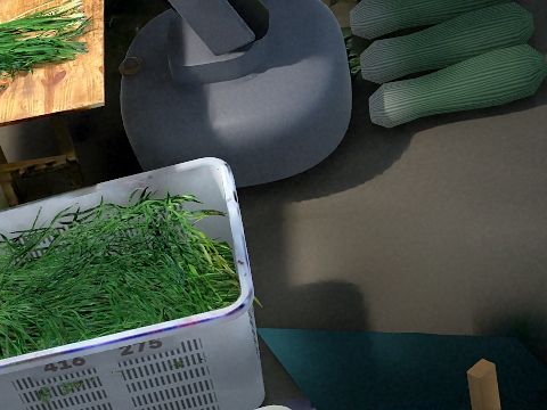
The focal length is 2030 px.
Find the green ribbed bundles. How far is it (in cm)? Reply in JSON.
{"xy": [512, 73], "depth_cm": 495.0}
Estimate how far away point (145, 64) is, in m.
5.05
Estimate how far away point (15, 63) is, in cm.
458.8
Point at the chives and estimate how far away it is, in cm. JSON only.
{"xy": [116, 292], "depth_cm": 447.1}
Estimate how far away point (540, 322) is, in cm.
449.4
